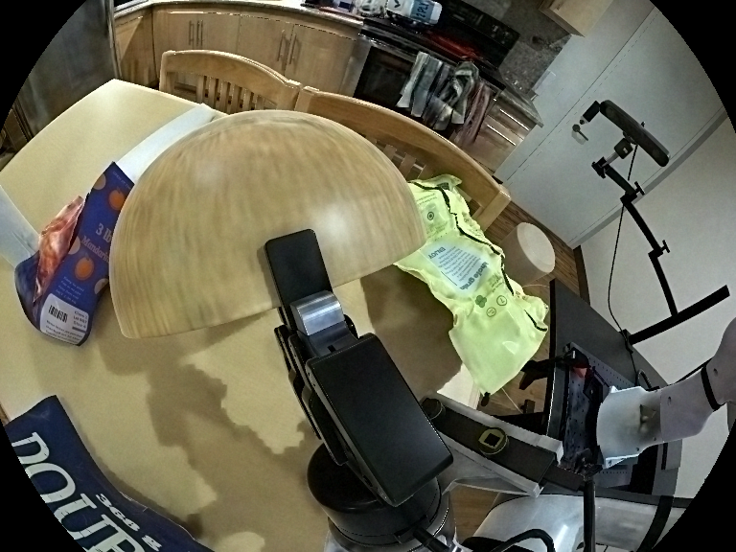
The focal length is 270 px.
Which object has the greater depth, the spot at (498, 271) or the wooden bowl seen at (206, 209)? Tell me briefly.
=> The farther one is the spot at (498, 271).
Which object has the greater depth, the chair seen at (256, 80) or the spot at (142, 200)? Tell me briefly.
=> The farther one is the chair seen at (256, 80).
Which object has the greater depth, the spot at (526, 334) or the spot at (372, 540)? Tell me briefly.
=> The farther one is the spot at (526, 334).
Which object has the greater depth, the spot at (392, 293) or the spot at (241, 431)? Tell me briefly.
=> The farther one is the spot at (392, 293).
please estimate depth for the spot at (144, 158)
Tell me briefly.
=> Its depth is about 33.9 cm.
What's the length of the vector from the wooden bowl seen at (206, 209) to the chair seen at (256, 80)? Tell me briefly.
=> ~55.1 cm
